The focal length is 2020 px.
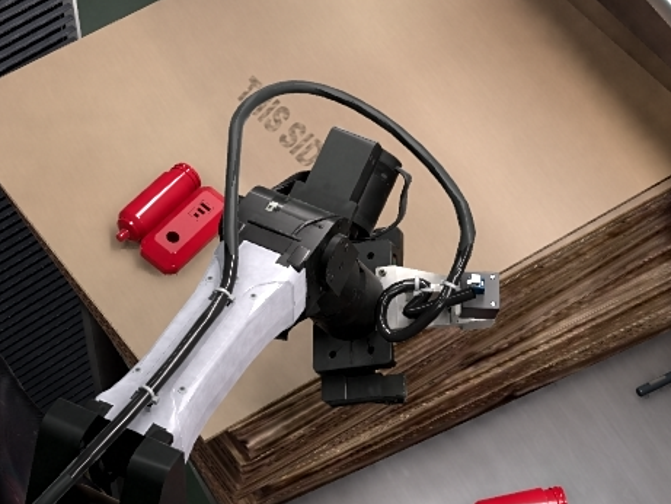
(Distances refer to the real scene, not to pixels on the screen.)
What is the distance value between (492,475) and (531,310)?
0.504 feet

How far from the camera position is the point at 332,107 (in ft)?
6.05

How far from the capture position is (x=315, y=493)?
1.78 m

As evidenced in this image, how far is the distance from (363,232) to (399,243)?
9.7 centimetres

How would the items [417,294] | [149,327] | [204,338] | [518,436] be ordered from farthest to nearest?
[518,436] → [149,327] → [417,294] → [204,338]

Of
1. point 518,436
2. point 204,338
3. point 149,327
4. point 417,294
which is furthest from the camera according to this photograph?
point 518,436

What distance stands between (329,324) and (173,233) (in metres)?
0.29

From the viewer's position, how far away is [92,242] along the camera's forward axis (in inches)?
68.52

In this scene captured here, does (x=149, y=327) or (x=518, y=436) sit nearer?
(x=149, y=327)

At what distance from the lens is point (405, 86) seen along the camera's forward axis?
1860 millimetres

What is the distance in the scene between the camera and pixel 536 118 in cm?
183.1

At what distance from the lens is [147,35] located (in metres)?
1.91

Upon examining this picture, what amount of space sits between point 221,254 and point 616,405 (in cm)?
60.1

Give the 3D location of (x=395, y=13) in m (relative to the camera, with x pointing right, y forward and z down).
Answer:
(0.057, 1.925, -0.226)

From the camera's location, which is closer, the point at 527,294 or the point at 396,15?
the point at 527,294

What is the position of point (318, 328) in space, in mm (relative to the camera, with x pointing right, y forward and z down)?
(-13, 1548, 58)

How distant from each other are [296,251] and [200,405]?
5.28 inches

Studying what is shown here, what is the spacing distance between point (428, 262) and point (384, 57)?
0.26 metres

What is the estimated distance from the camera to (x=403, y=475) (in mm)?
1791

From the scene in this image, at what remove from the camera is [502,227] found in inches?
68.68

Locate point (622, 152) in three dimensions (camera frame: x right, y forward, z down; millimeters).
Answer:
(255, 1802, -89)

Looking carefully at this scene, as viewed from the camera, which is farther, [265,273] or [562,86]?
[562,86]

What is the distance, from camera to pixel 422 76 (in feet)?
6.13
